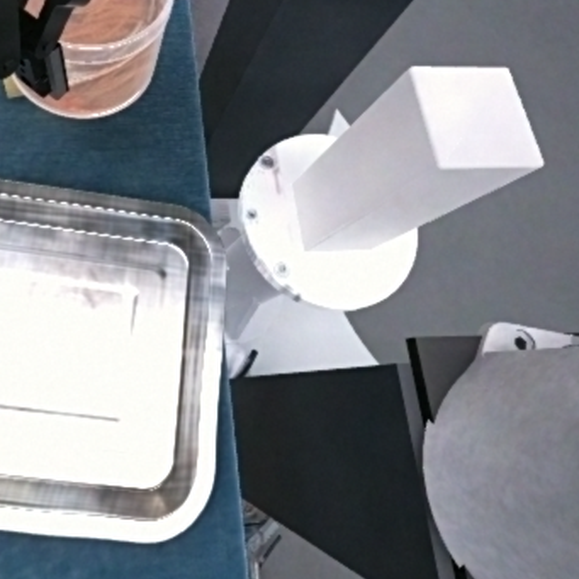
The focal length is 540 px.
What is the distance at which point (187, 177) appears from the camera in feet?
1.197

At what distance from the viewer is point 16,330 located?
30.7cm

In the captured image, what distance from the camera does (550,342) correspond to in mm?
425

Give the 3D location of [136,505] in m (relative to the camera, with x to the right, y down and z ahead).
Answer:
(-0.088, 0.112, 0.313)

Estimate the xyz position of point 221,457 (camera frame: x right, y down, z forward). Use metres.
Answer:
(-0.047, 0.093, 0.344)

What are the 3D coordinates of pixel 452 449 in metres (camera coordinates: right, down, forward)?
(0.082, 0.082, 0.371)

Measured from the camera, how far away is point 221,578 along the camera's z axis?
33.4 cm

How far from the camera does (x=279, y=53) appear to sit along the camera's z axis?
620 mm

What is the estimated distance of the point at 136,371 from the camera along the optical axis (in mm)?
330

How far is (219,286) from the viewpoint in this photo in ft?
1.120

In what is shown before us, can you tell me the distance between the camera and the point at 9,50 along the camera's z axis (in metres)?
0.151

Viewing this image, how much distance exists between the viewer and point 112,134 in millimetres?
350
